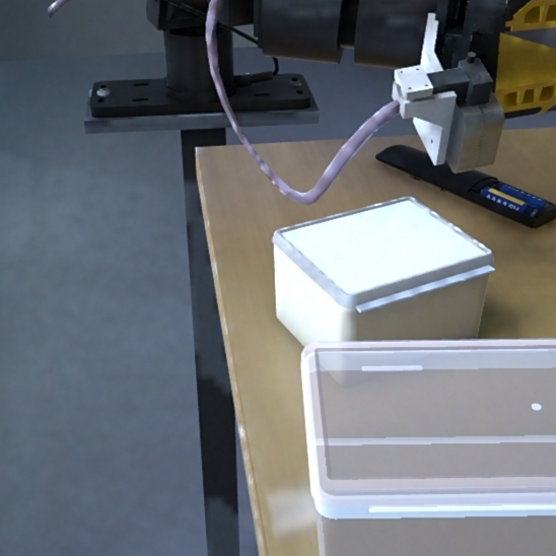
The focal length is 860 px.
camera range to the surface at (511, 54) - 21.4 in
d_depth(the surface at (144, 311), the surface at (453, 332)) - 54.3 in
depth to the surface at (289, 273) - 18.5 in
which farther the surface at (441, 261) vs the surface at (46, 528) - the surface at (46, 528)
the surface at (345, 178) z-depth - 26.4 in
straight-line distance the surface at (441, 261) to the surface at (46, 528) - 42.2 in
